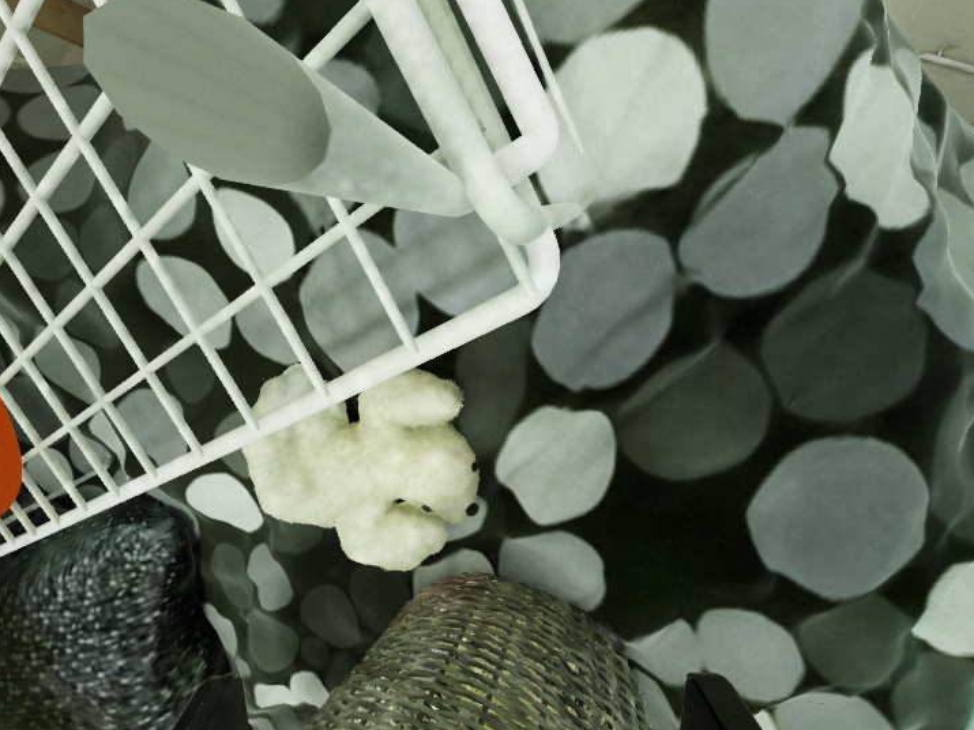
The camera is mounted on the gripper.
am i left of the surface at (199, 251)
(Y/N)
N

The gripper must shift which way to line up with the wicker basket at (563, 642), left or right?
right

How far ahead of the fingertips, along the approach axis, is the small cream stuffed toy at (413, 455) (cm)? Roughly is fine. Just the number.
13

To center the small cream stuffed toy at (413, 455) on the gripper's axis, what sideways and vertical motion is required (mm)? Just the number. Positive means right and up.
(-28, -29)

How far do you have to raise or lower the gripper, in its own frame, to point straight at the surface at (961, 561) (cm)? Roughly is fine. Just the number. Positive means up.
-6

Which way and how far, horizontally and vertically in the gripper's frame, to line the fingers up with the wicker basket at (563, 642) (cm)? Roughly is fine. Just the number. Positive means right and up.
(7, -15)

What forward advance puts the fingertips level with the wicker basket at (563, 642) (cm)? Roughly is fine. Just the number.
11

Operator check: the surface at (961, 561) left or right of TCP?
right

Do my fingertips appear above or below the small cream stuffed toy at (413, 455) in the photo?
below

